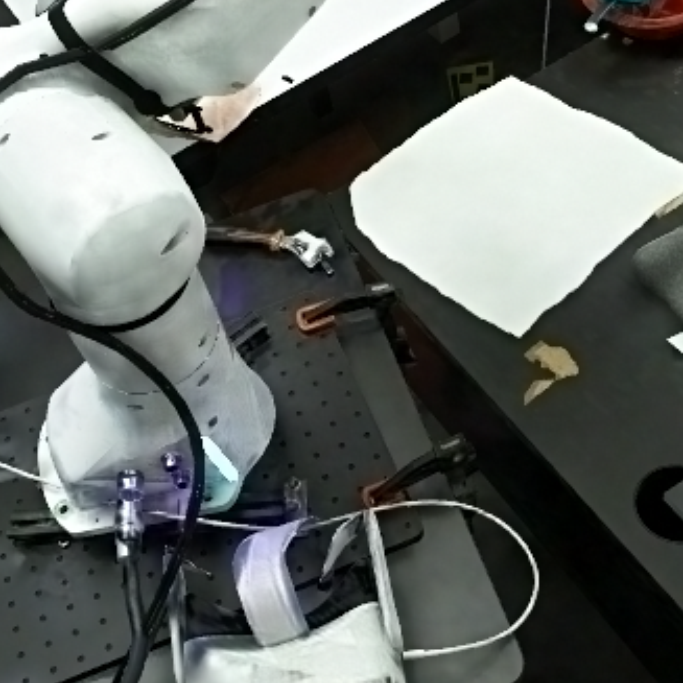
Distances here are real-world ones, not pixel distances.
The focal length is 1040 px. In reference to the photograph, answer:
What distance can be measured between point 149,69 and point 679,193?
0.64 metres

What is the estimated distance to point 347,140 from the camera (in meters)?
2.31

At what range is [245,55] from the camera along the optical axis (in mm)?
654

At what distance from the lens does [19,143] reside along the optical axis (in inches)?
24.81

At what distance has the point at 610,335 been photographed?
40.04 inches

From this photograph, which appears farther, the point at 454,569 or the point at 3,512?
the point at 3,512

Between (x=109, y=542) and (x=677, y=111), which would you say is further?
(x=677, y=111)

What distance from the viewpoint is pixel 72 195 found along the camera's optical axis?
0.60 metres

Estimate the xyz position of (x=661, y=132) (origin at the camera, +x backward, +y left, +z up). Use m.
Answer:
(-1.163, -0.354, 0.230)

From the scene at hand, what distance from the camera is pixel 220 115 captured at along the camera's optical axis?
4.701 feet

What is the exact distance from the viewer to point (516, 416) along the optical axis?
98.1 cm

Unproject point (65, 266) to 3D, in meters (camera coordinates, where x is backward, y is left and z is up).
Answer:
(-0.603, 0.160, 0.043)

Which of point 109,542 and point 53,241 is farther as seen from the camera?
point 109,542

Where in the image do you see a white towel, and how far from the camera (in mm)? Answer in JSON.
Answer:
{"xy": [435, 207], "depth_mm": 1151}

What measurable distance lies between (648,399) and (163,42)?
1.849 feet

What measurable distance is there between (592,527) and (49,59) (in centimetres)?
62.8

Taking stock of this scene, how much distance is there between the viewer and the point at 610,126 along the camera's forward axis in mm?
1175

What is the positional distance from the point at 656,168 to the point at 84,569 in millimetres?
721
